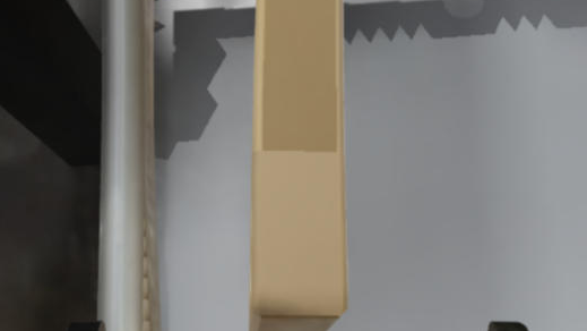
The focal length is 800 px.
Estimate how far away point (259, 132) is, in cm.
17.6
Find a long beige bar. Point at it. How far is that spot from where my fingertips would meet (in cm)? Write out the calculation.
Where the fingertips would meet: at (294, 325), depth ≈ 18.0 cm
Long beige bar: at (301, 65), depth ≈ 18.0 cm
Forward = object depth - fingertip depth = 18.0 - 18.0 = 0.0 cm
Right of the fingertips ≈ 0.2 cm
Down from the fingertips ≈ -5.8 cm
Distance = sqrt(forward^2 + right^2 + down^2) = sqrt(0.0^2 + 0.2^2 + (-5.8)^2) = 5.8 cm
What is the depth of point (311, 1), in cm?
18.5
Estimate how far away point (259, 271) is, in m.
0.17
